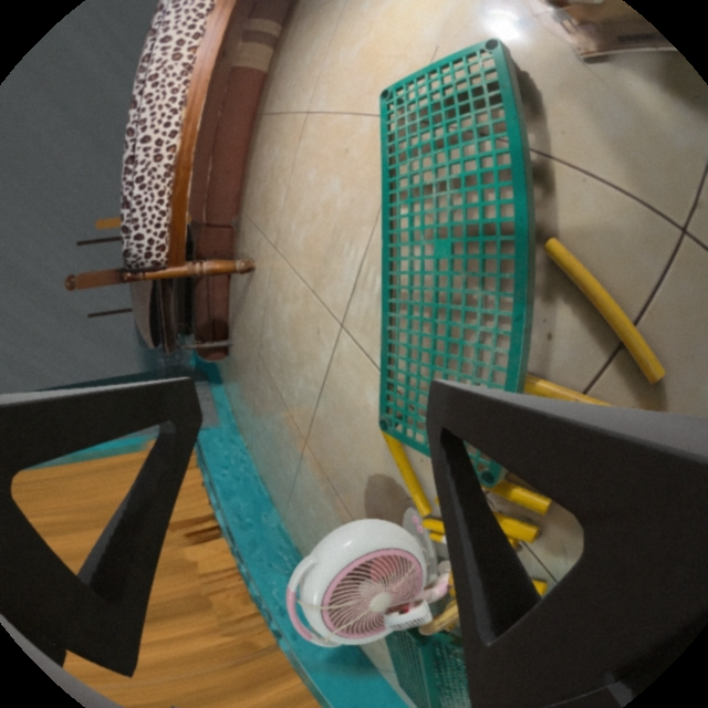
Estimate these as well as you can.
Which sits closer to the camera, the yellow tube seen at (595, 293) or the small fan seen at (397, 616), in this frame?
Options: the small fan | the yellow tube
the yellow tube
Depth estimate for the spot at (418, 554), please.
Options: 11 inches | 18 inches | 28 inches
18 inches
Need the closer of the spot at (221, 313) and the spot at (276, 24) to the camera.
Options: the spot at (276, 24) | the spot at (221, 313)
the spot at (276, 24)
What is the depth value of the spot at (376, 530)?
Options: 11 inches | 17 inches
17 inches
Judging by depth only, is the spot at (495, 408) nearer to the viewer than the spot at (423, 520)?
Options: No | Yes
Yes
